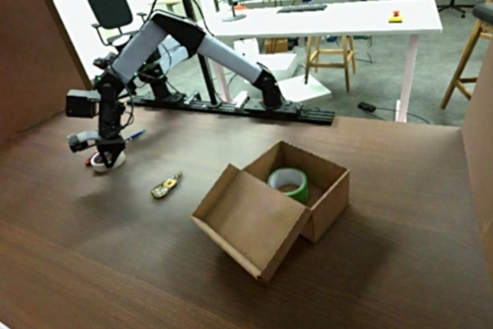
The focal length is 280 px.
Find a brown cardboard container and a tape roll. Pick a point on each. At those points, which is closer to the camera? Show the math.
Brown cardboard container: pixel (255, 241), depth ~ 50.5 cm
Tape roll: pixel (95, 161), depth ~ 87.2 cm
Compare the depths: 50.5 < 87.2
Answer: brown cardboard container
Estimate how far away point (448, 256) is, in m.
0.498
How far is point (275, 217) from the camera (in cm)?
51.7
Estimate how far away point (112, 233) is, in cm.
64.6
